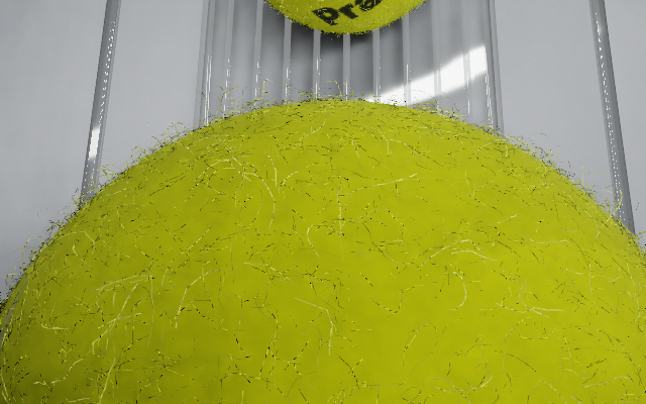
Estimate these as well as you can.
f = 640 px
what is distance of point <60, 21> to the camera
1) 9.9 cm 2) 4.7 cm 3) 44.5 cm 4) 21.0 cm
4

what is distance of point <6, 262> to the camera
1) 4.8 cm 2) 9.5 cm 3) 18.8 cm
3

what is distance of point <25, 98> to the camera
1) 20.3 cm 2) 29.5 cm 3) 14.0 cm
1

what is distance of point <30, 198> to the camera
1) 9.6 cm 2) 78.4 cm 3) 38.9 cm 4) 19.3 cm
4

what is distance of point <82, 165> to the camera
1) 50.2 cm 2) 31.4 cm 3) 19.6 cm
3

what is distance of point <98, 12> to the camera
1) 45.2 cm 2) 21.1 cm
2

